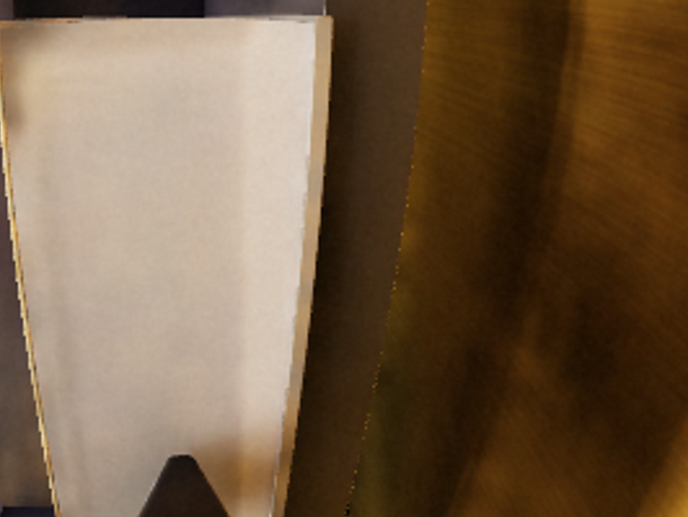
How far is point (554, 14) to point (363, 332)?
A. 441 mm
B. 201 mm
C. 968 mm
B.
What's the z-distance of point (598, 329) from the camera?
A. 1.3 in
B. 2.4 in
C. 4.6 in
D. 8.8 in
D.
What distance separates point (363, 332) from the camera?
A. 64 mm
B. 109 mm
B.
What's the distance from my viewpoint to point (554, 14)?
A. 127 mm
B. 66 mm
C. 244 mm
C.
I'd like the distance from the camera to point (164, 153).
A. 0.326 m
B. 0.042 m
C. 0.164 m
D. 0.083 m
D.
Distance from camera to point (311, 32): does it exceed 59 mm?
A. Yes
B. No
A.
